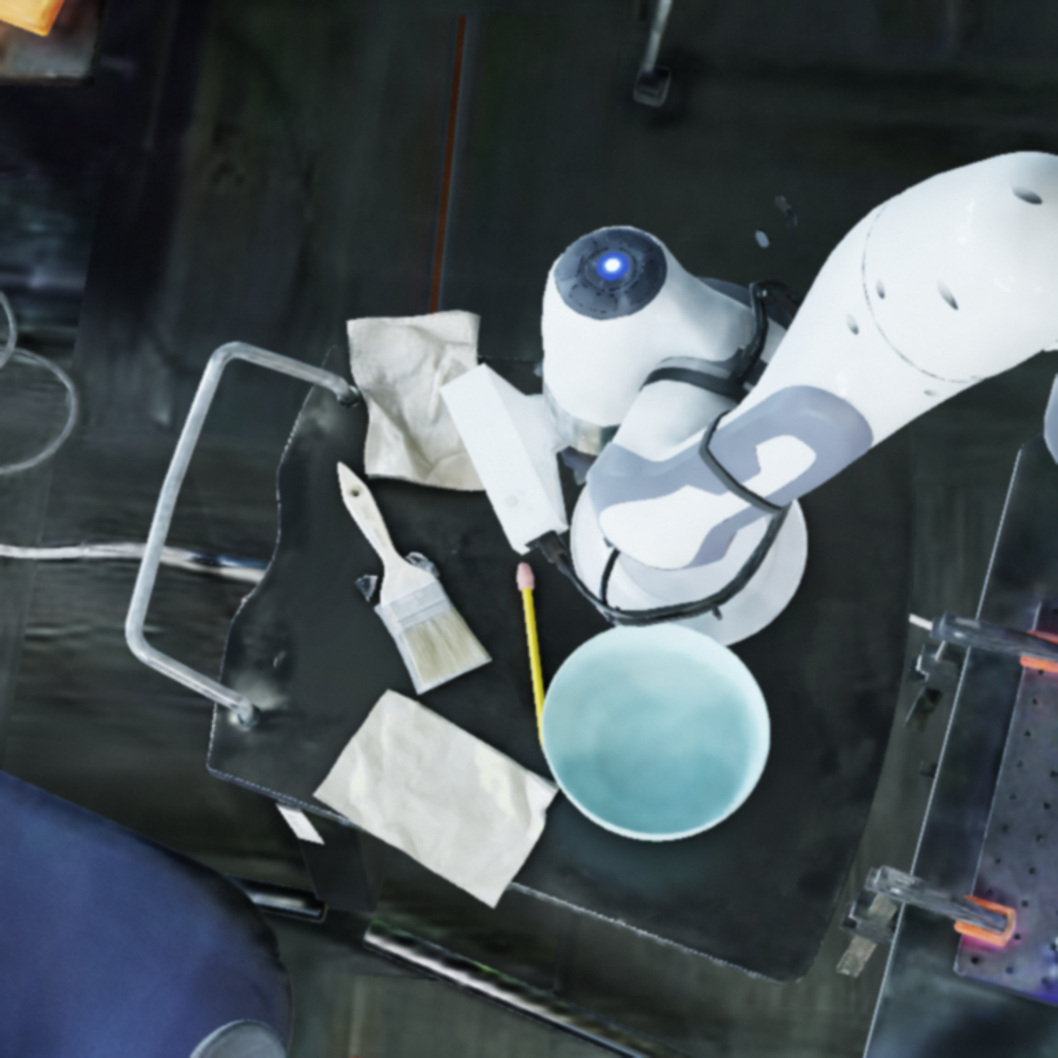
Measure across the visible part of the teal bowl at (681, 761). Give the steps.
Real span ≈ 17.2 cm
Opposite edges: (541, 731), (770, 731)
Span in the image = 770 − 541 = 229 px
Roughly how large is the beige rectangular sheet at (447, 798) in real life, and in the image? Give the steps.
Real span ≈ 16.5 cm
Opposite edges: (350, 739), (531, 849)
Span in the image = √((531 − 350)² + (849 − 739)²) = 212 px
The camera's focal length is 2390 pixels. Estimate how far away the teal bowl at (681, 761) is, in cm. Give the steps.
Depth = focal length × real span ÷ span in the image = 2390 × 17.2 ÷ 229 = 179.5 cm
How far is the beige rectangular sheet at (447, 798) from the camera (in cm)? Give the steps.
Depth = focal length × real span ÷ span in the image = 2390 × 16.5 ÷ 212 = 186.0 cm
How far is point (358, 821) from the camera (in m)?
1.824
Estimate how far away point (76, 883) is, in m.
2.059
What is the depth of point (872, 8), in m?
2.979
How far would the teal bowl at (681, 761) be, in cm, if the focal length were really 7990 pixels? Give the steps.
Depth = focal length × real span ÷ span in the image = 7990 × 17.2 ÷ 229 = 600.1 cm
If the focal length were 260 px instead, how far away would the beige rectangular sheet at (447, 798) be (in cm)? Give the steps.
Depth = focal length × real span ÷ span in the image = 260 × 16.5 ÷ 212 = 20.2 cm
